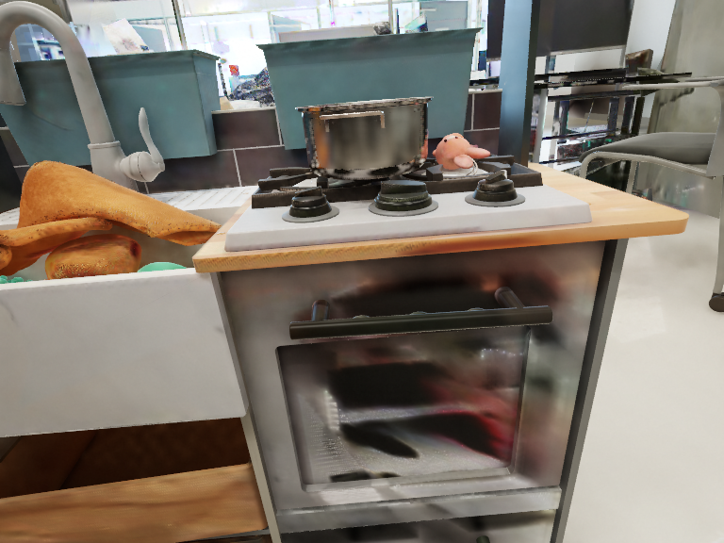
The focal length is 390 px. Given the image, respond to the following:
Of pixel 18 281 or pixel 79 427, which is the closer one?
pixel 79 427

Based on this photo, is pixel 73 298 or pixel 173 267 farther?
pixel 173 267

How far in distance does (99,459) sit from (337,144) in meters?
0.581

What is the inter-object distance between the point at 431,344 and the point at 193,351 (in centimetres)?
21.5

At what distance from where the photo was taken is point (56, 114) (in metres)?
0.473

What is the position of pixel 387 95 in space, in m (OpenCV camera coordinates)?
(0.032, -0.216, 0.479)

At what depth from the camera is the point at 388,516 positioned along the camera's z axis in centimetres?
45.6

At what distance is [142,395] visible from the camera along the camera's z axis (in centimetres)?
35.1

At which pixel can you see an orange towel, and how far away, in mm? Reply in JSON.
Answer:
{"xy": [72, 206], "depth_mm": 362}

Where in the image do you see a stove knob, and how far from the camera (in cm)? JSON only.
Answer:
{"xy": [494, 189], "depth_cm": 32.3}

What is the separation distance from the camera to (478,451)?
43.5 cm

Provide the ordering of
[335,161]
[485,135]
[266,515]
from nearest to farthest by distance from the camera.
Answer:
[335,161] < [266,515] < [485,135]

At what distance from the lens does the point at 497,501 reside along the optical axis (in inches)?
17.85

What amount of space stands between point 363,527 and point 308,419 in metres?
0.170

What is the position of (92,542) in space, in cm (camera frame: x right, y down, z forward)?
(-30.4, 30.6, 44.0)

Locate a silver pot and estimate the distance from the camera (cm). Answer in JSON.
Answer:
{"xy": [399, 141], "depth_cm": 33.2}

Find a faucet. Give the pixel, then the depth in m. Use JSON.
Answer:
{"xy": [26, 12], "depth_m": 0.400}

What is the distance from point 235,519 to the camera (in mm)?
451

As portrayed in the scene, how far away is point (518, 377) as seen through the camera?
0.396 meters

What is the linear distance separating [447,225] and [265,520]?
1.333ft

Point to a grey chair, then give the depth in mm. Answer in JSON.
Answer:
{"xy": [702, 148], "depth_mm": 1167}

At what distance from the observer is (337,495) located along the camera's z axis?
44.0 cm
